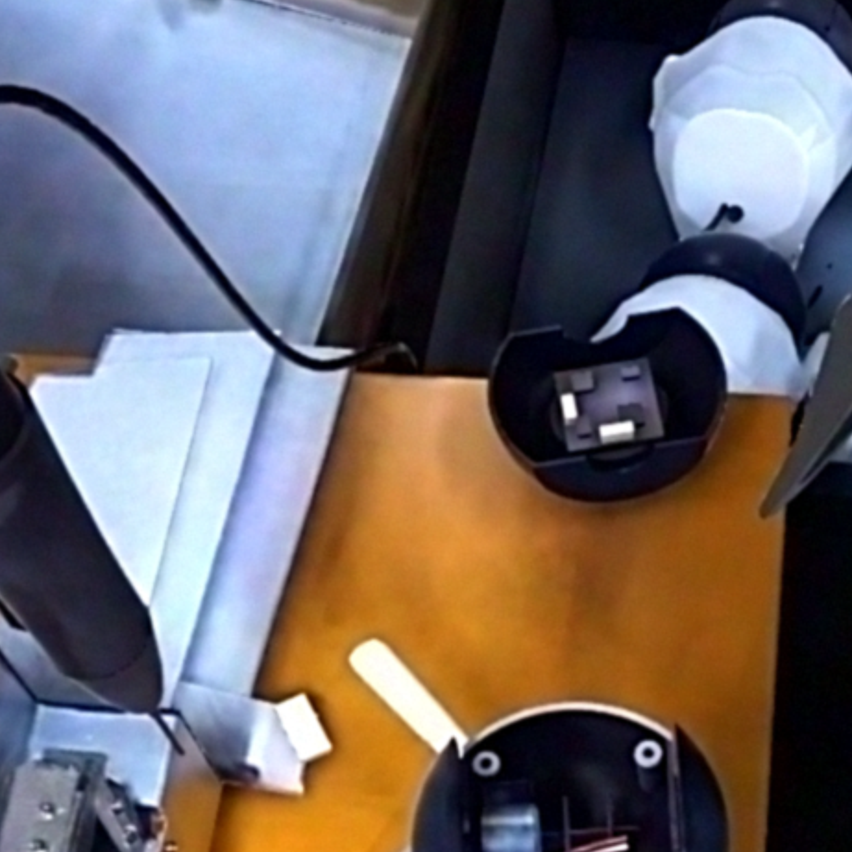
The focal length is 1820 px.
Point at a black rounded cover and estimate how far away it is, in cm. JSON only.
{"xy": [572, 446], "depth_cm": 79.0}
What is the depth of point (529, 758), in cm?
63.7
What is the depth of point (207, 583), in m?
0.791
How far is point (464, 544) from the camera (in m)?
0.815
